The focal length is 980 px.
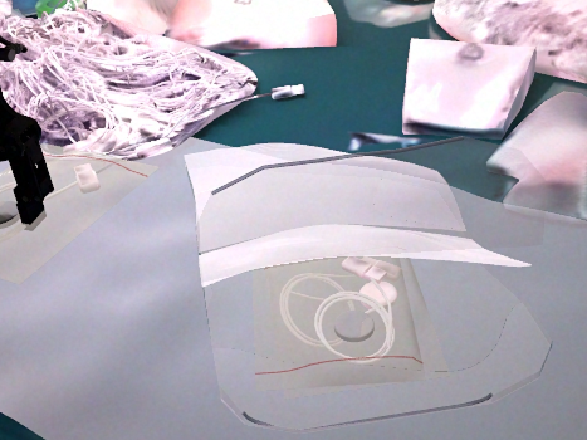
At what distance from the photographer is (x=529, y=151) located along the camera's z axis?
88.4 centimetres

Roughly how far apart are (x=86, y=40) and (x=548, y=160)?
496 millimetres

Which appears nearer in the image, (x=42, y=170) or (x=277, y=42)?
(x=42, y=170)

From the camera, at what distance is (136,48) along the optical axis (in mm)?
1069

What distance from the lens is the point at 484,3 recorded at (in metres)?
1.083

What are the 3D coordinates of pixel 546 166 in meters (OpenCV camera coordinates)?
(0.223, -0.047, 0.863)

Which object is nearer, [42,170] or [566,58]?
[42,170]

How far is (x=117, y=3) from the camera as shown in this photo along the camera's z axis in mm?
1132

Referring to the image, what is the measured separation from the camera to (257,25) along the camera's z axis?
3.612 ft

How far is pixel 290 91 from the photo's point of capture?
101.0cm

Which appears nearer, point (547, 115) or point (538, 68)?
point (547, 115)

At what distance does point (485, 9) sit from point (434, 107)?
19.2cm

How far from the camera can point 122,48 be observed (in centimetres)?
106.0

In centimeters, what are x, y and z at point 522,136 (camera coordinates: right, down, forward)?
(21.3, -7.8, 90.8)

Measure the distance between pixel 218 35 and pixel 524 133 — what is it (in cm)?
38.3

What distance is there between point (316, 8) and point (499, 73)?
0.795ft

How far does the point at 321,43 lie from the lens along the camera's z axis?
3.628ft
